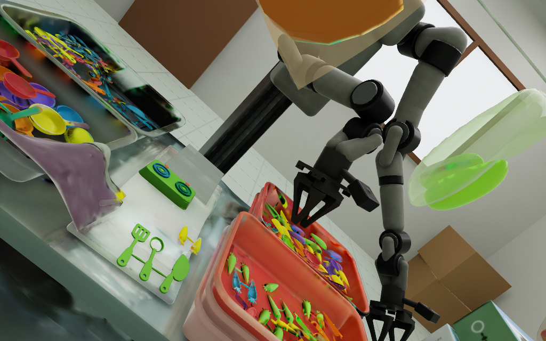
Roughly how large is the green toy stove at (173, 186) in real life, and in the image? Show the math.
Physical span ≈ 8.6 cm
Opposite edges: (147, 165), (191, 201)
Apparent span = sqrt((191 - 147)^2 + (201 - 165)^2) = 57 px
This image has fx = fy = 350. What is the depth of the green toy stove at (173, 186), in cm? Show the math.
Depth = focal length * physical span / apparent span = 350 * 8.6 / 57 = 52.8 cm
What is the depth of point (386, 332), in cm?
78.6
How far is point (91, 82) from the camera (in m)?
0.612
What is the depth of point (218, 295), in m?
0.345
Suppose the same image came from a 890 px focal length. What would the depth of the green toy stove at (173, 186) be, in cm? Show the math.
Depth = focal length * physical span / apparent span = 890 * 8.6 / 57 = 134.3 cm
